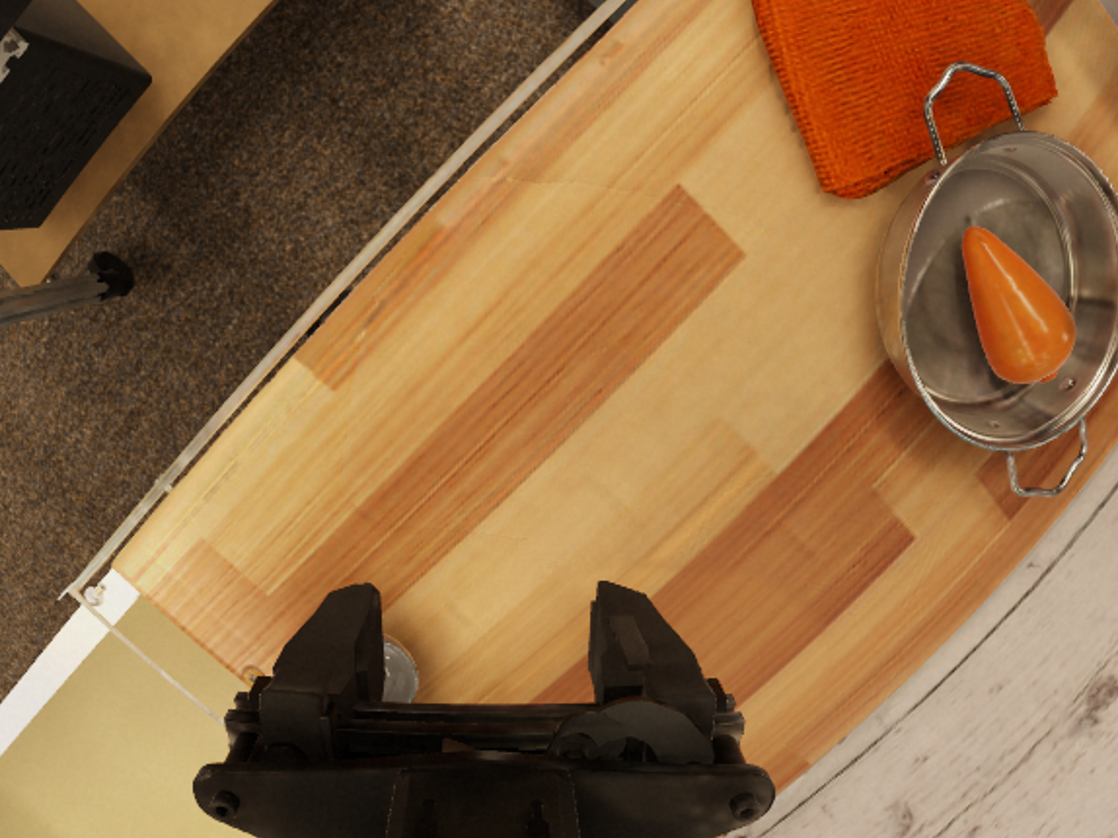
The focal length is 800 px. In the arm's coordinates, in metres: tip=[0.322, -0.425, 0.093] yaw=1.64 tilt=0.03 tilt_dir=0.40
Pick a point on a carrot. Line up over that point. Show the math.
Carrot: at (1007, 287)
Where the gripper would land: (488, 531)
Gap right in the image ≈ 0.158 m
Gap up in the image ≈ 0.080 m
Image right, in the arm's axes = (cos(yaw), sin(yaw)) = (cos(1.64), sin(1.64)) = (-0.069, 0.998)
Image up, in the arm's axes = (-sin(yaw), cos(yaw)) = (-0.998, -0.069)
Move = gap right × image right + gap up × image up = 0.158 × (-0.069, 0.998) + 0.080 × (-0.998, -0.069) = (-0.091, 0.152) m
New position = tip + move = (0.322, -0.425) + (-0.091, 0.152) = (0.231, -0.273) m
Length of the move = √((-0.091)² + 0.152²) = 0.177 m
Lined up already (within 0.02 m)? 0.177 ≥ 0.02, so no
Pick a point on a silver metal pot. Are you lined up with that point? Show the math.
Silver metal pot: at (924, 314)
Where the gripper would land: (488, 531)
Gap right in the image ≈ 0.140 m
Gap up in the image ≈ 0.068 m
Image right, in the arm's axes = (cos(yaw), sin(yaw)) = (cos(1.64), sin(1.64)) = (-0.069, 0.998)
Image up, in the arm's axes = (-sin(yaw), cos(yaw)) = (-0.998, -0.069)
Move = gap right × image right + gap up × image up = 0.140 × (-0.069, 0.998) + 0.068 × (-0.998, -0.069) = (-0.078, 0.135) m
New position = tip + move = (0.322, -0.425) + (-0.078, 0.135) = (0.244, -0.290) m
Length of the move = √((-0.078)² + 0.135²) = 0.156 m
Lined up (within 0.02 m)? 0.156 ≥ 0.02, so no
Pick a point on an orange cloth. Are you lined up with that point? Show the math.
Orange cloth: at (836, 0)
Where the gripper would land: (488, 531)
Gap right in the image ≈ 0.103 m
Gap up in the image ≈ 0.163 m
Image right, in the arm's axes = (cos(yaw), sin(yaw)) = (cos(1.64), sin(1.64)) = (-0.069, 0.998)
Image up, in the arm's axes = (-sin(yaw), cos(yaw)) = (-0.998, -0.069)
Move = gap right × image right + gap up × image up = 0.103 × (-0.069, 0.998) + 0.163 × (-0.998, -0.069) = (-0.170, 0.092) m
New position = tip + move = (0.322, -0.425) + (-0.170, 0.092) = (0.152, -0.333) m
Length of the move = √((-0.170)² + 0.092²) = 0.193 m
Lined up (within 0.02 m)? 0.193 ≥ 0.02, so no
